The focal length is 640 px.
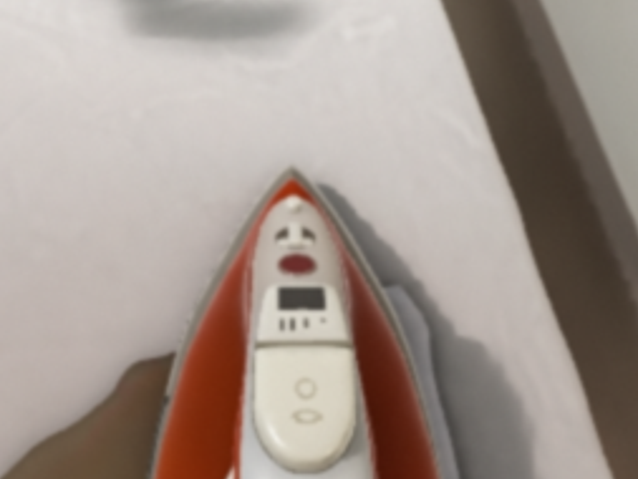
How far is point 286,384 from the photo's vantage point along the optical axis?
17.7cm

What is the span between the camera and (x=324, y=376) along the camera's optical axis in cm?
17.9

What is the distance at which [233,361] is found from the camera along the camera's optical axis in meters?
0.233

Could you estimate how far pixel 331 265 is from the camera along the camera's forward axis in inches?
9.20

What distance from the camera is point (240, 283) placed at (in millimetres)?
248

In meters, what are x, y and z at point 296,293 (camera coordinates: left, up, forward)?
(0.008, -0.015, 0.197)

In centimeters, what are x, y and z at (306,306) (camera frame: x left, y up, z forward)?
(0.5, -1.9, 19.4)

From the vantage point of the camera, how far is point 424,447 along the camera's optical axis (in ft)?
0.814

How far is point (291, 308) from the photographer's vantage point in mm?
193

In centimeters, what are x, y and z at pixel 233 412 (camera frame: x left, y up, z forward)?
(3.1, -5.7, 22.7)

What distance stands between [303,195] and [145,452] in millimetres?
128

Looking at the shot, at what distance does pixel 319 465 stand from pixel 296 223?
0.322 ft

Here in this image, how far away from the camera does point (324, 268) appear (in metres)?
0.230

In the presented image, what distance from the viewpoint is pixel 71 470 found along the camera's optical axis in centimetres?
27.7

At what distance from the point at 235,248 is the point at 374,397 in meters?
0.085
